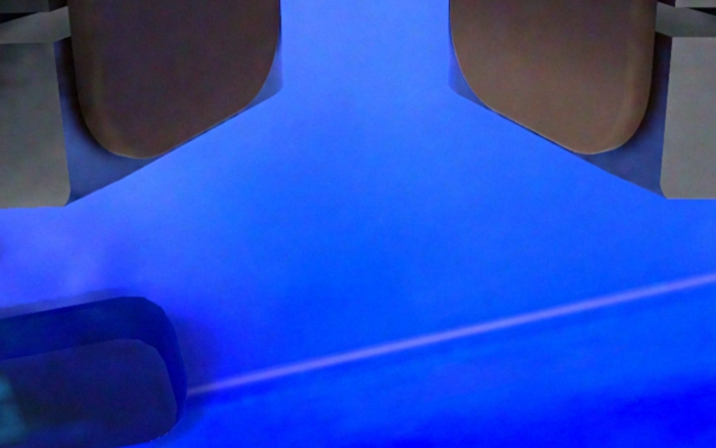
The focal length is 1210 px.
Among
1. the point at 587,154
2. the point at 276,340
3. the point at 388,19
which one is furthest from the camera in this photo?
the point at 276,340

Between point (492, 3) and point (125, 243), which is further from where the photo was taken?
point (125, 243)

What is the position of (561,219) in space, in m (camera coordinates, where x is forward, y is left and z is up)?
(0.200, -0.034, 0.001)

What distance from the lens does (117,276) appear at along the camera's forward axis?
19.8 cm

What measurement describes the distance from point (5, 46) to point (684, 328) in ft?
0.441

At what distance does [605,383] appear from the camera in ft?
0.643

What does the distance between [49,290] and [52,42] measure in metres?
0.101

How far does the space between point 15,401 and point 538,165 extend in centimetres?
9.0

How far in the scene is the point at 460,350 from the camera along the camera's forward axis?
0.678ft

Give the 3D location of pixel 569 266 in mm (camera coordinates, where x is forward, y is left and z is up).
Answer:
(204, -36, -7)

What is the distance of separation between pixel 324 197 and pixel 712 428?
0.070m

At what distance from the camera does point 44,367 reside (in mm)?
189

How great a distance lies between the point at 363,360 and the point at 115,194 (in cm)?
5.1

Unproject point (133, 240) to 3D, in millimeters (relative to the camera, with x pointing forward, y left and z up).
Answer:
(195, 36, -3)

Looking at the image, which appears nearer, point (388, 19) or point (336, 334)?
point (388, 19)

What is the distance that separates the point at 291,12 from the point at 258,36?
0.054 meters

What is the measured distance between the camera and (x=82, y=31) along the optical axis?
0.104m

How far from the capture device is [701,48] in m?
0.103

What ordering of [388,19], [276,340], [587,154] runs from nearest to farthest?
[587,154]
[388,19]
[276,340]

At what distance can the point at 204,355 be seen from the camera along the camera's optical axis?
0.205m

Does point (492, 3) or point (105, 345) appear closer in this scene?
point (492, 3)

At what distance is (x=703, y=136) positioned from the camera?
0.106m

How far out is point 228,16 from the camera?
12.2 centimetres
